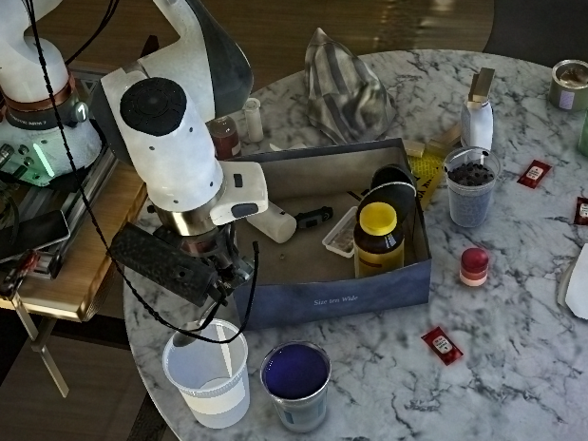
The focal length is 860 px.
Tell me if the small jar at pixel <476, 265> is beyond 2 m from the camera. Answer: Nope.
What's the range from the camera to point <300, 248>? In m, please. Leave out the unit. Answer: 1.46
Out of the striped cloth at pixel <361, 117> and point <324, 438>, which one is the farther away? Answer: striped cloth at pixel <361, 117>
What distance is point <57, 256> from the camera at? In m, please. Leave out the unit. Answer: 1.50
